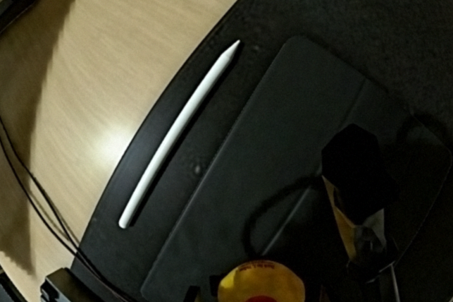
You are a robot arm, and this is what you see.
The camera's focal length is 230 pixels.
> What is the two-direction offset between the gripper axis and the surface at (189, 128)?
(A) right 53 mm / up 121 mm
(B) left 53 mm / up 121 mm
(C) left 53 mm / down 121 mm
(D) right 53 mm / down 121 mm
B
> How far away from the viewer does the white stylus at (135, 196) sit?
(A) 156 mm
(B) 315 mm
A
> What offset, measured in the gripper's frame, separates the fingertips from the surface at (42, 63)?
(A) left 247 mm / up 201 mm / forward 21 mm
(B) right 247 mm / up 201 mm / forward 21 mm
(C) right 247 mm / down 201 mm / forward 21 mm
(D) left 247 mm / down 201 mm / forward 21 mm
A
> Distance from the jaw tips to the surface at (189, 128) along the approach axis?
16 mm
